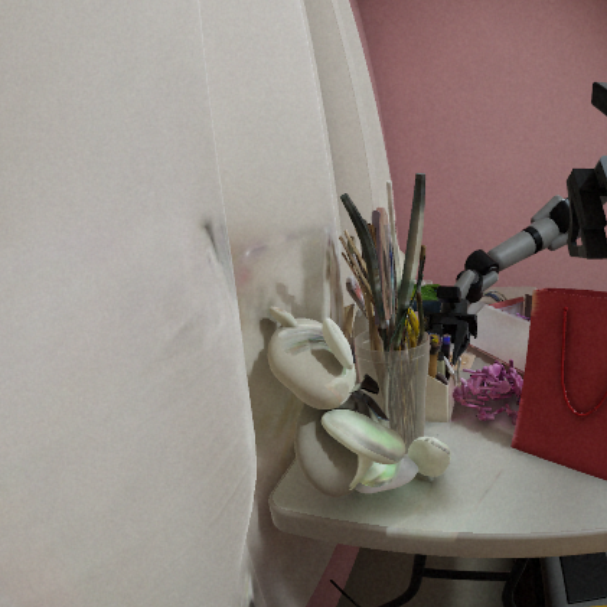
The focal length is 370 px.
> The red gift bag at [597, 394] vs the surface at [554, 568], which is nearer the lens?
The red gift bag at [597, 394] sits closer.
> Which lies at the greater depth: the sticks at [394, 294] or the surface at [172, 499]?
The sticks at [394, 294], it's more distant.
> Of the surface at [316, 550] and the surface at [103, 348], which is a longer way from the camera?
The surface at [316, 550].
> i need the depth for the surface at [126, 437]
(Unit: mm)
The surface at [126, 437] sits about 184 mm away.
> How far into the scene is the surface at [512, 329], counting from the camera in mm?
Somewhere near 781 mm.
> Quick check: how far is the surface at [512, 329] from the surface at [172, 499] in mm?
About 822 mm apart.
